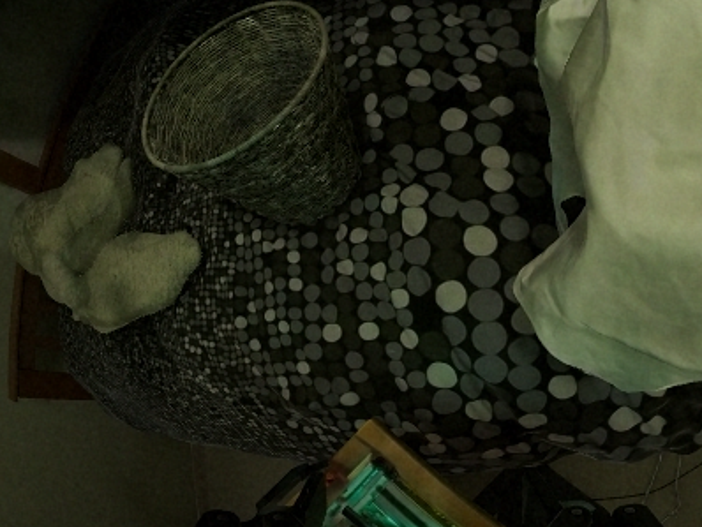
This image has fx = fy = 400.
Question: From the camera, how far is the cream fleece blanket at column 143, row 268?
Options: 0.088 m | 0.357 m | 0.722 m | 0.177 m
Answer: 0.722 m

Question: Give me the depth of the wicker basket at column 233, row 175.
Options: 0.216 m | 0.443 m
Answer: 0.443 m

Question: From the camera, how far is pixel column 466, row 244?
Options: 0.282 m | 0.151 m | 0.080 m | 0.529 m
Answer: 0.529 m

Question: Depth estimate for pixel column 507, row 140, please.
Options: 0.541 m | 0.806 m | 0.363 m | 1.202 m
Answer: 0.541 m

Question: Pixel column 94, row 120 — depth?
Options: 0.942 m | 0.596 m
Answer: 0.942 m

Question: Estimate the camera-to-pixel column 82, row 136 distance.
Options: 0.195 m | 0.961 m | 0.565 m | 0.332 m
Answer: 0.961 m

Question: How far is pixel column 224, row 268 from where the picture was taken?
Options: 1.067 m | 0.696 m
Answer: 0.696 m

